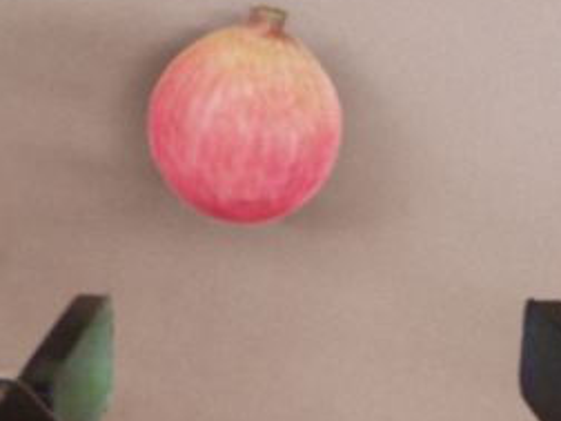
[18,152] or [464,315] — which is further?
[464,315]

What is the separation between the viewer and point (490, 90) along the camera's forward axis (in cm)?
29.2

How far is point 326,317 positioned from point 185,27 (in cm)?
15.5

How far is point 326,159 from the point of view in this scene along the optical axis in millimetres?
238

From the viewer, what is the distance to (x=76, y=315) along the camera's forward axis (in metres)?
0.116

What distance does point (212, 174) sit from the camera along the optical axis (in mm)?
226

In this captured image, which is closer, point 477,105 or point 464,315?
point 477,105

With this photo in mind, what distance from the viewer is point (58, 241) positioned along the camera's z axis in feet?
0.995

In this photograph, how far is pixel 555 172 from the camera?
0.995 feet

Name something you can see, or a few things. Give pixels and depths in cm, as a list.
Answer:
- pomegranate (234, 128): 21.8 cm

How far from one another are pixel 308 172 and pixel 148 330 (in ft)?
0.442

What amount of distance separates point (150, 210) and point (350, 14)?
0.130 m

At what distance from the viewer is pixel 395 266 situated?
31.3cm

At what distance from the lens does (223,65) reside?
224 millimetres

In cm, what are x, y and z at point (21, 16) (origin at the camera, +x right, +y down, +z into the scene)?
(-11.6, -8.6, 27.6)

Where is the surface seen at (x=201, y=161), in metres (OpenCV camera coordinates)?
(-0.028, -0.018, 0.225)

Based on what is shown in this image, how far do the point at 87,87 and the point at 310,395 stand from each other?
0.187m
